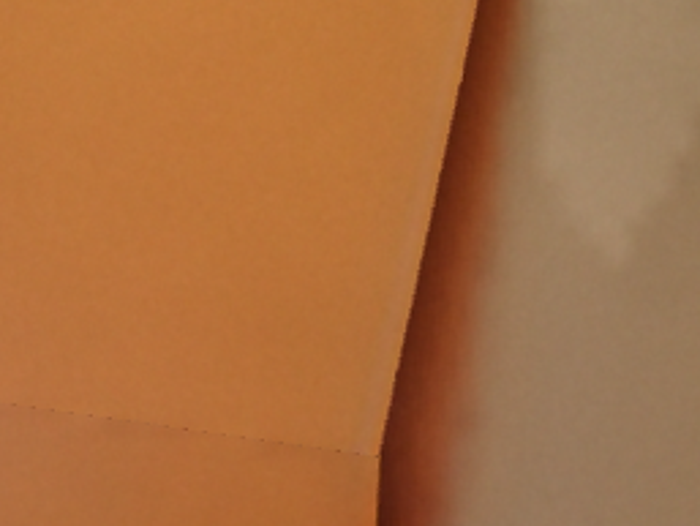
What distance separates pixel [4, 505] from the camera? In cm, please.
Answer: 23.2
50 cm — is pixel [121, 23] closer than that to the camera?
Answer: Yes
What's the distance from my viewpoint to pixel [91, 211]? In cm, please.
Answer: 24.5
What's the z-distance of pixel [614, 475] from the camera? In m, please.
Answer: 0.170
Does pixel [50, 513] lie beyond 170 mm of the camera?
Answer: Yes
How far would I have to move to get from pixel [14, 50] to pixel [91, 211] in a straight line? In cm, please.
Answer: 7.6
